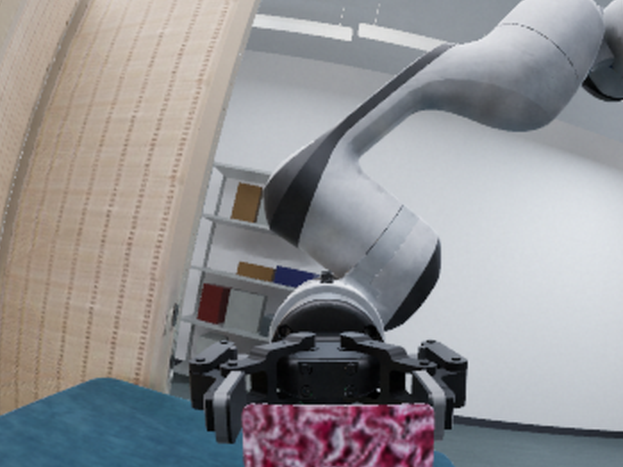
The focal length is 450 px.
How far does pixel (343, 393) lie from the point of view of this shot? 22.1 cm
Checking: how far is pixel (163, 268) from my camera right now? 83.7 cm
How far is pixel (184, 216) from me, looking through this camera? 83.5 cm
Which of pixel (227, 0) and pixel (281, 230) is the camera farther from? Pixel (227, 0)
Of pixel (132, 81) and pixel (479, 84), which lies nearer to the camera? Pixel (479, 84)
